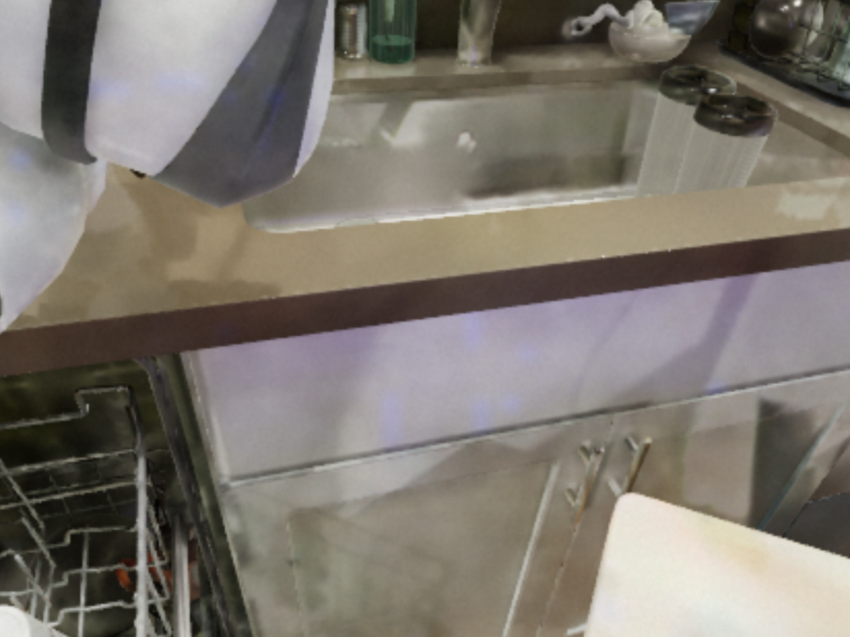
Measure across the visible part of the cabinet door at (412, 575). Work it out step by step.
Real size ≈ 41.7 cm
Opposite edges: (247, 605), (567, 547)
Size in pixels = √((567 - 247)² + (605 - 547)²) = 325 px
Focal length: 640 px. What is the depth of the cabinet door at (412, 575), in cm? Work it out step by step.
Depth = focal length · real size / size in pixels = 640 · 41.7 / 325 = 82.1 cm
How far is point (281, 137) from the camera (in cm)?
23.9
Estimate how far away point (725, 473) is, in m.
0.873
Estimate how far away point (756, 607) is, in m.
0.400
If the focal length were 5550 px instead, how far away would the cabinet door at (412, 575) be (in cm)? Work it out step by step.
Depth = focal length · real size / size in pixels = 5550 · 41.7 / 325 = 712.1 cm
